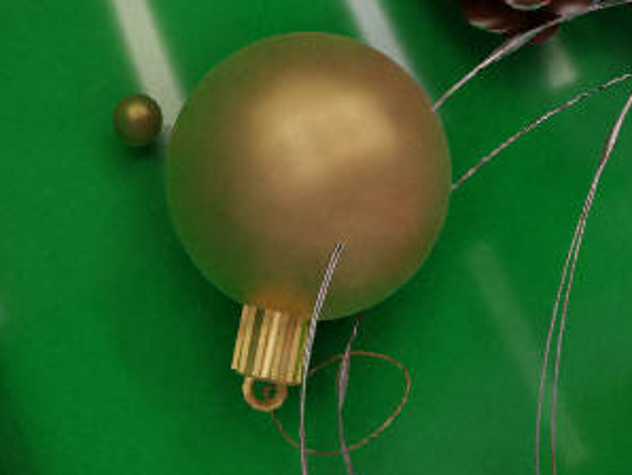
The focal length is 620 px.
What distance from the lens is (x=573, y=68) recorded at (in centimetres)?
10.6

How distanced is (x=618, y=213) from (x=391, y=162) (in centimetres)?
6.9

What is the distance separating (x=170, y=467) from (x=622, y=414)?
7.8 cm

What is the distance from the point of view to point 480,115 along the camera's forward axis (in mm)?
98

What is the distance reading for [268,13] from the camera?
3.51 inches

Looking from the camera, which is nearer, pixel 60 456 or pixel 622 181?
pixel 60 456

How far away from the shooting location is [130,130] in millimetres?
76

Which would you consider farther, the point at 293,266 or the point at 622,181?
the point at 622,181

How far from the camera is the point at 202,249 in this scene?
6.1 cm

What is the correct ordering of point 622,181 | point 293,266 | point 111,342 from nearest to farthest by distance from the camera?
1. point 293,266
2. point 111,342
3. point 622,181

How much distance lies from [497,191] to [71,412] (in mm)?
73

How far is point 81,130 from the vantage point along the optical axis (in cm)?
8.0

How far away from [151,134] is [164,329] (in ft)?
0.083

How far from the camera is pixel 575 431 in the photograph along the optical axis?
0.317 ft

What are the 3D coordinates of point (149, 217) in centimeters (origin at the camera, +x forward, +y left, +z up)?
(8.1, 2.3, 0.2)

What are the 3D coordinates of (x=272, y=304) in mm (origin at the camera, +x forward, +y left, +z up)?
(63, 5, -7)

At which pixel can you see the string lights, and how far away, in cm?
[607,141], 6.1 cm

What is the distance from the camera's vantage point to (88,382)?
0.076m
